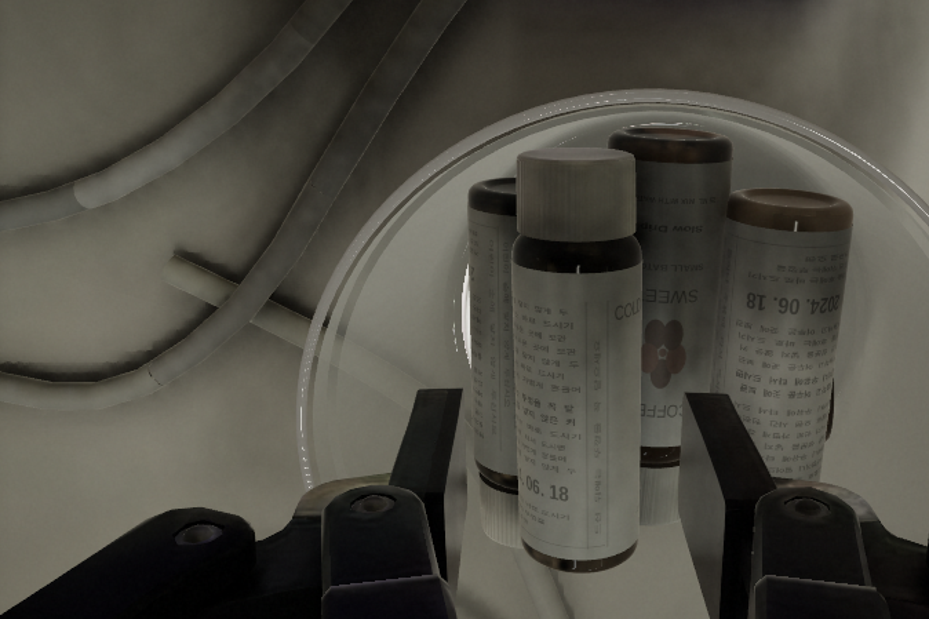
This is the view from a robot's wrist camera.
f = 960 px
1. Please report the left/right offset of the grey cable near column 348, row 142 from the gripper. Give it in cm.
Left 4.6 centimeters.
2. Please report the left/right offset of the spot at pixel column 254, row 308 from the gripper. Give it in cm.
Left 7.3 centimeters.
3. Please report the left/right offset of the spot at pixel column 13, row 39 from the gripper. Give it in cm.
Left 13.3 centimeters.
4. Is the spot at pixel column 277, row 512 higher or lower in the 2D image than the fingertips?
Lower.
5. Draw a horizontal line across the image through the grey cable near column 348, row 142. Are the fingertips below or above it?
Below.
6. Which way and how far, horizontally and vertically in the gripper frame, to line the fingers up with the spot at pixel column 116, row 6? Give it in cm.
Left 10.5 centimeters, up 6.9 centimeters.
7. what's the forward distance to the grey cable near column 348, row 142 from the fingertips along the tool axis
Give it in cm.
About 6.6 centimeters.
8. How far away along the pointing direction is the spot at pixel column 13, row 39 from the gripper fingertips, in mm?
About 101 millimeters.
